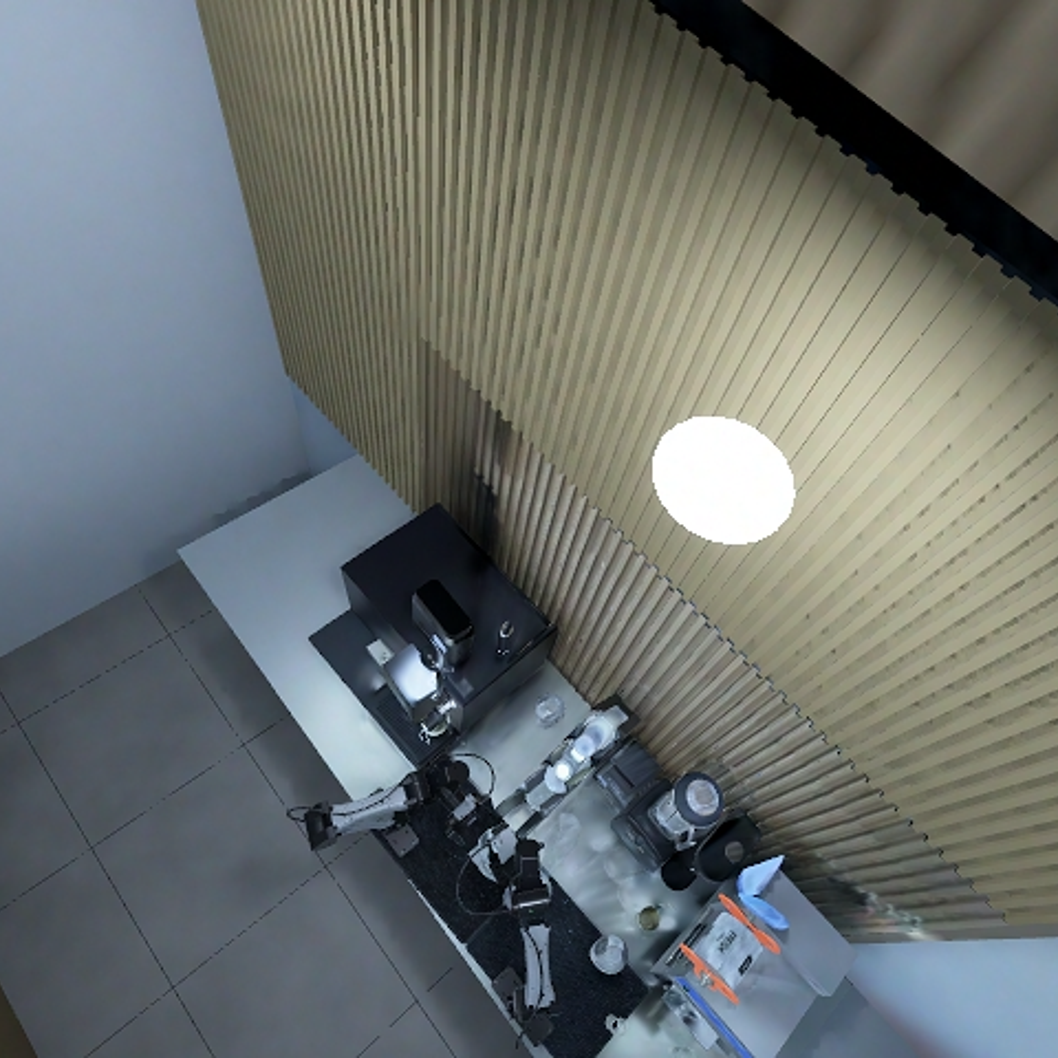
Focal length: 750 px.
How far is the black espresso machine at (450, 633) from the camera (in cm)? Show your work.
Real size: about 62.3 cm
Edge pixels: (374, 542), (504, 697)
Size in pixels = sqrt((504 - 374)^2 + (697 - 542)^2) = 202 px
Depth = focal length * real size / size in pixels = 750 * 62.3 / 202 = 231.3 cm
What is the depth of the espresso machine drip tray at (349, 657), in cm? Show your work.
Real size: about 55.6 cm
Edge pixels: (328, 624), (439, 753)
Size in pixels = sqrt((439 - 328)^2 + (753 - 624)^2) = 170 px
Depth = focal length * real size / size in pixels = 750 * 55.6 / 170 = 245.3 cm
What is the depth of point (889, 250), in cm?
89.1
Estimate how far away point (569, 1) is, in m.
1.026
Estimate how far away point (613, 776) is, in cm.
229.2
